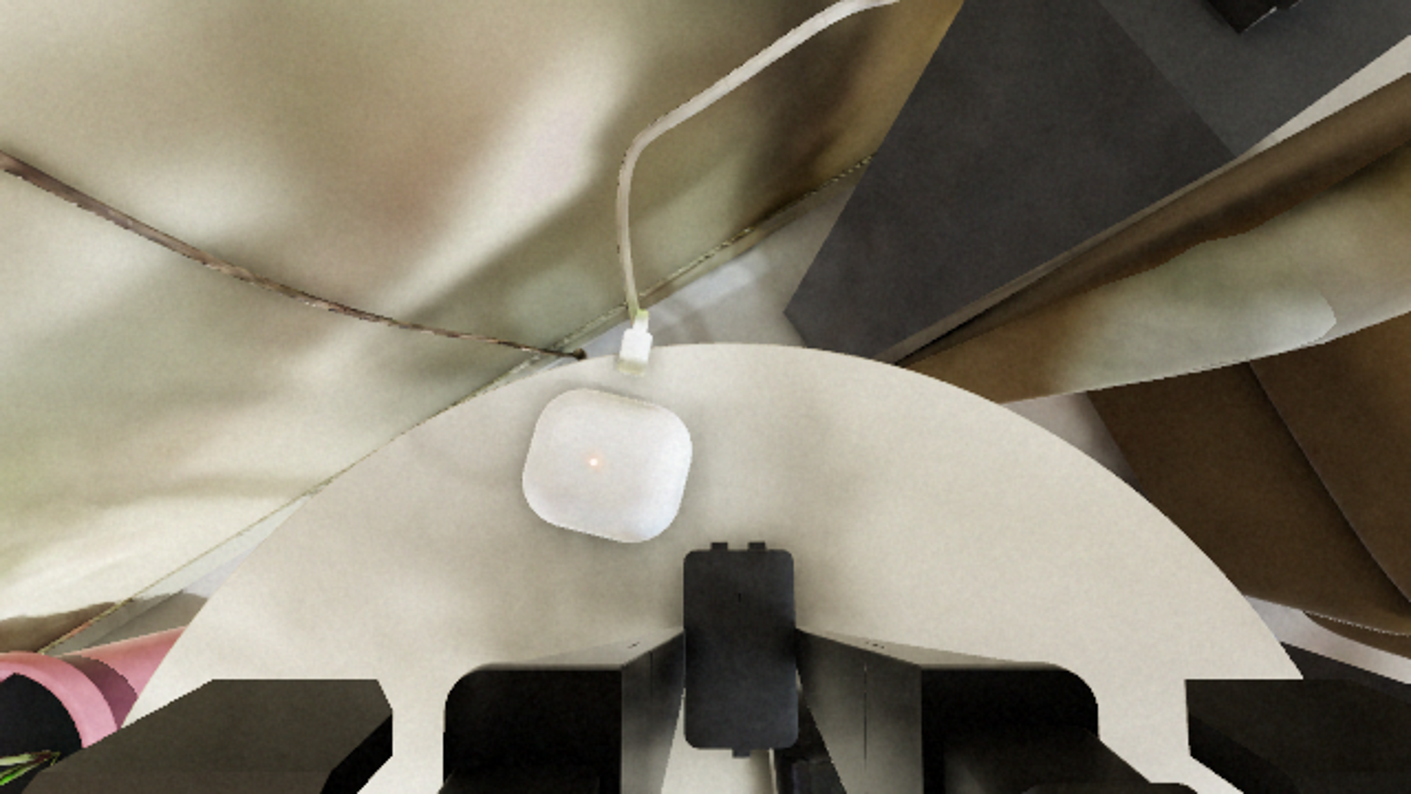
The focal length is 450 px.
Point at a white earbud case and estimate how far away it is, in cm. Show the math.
Position in the image: (642, 477)
Opposite edges: (531, 446), (685, 484)
Size in pixels = √((685 − 531)² + (484 − 446)²) = 159 px
Physical size ≈ 5.1 cm
Depth = focal length × physical size / size in pixels = 450 × 5.1 / 159 = 14.4 cm
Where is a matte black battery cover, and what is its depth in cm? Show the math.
Position in the image: (724, 618)
Opposite edges: (740, 549), (740, 758)
Size in pixels = 758 − 549 = 209 px
Physical size ≈ 6.1 cm
Depth = focal length × physical size / size in pixels = 450 × 6.1 / 209 = 13.1 cm
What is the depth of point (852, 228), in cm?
44.5
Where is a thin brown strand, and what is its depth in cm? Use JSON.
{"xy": [12, 162], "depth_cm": 18.8}
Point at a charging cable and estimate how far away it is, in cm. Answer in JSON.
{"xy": [638, 345], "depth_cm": 16.4}
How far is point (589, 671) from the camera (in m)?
0.074
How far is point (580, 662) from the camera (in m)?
0.077
